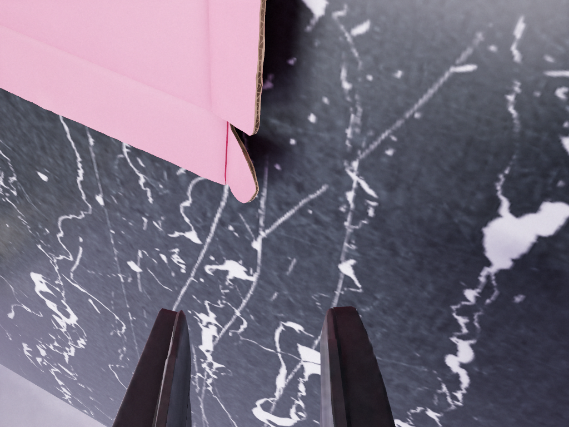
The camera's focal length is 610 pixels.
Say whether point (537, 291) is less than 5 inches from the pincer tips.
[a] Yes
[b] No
a
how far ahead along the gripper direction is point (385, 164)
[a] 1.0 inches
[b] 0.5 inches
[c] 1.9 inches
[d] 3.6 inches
c
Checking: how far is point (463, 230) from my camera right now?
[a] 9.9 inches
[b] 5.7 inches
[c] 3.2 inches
b
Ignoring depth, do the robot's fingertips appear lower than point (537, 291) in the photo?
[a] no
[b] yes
b
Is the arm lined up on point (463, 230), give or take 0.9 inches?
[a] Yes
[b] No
b
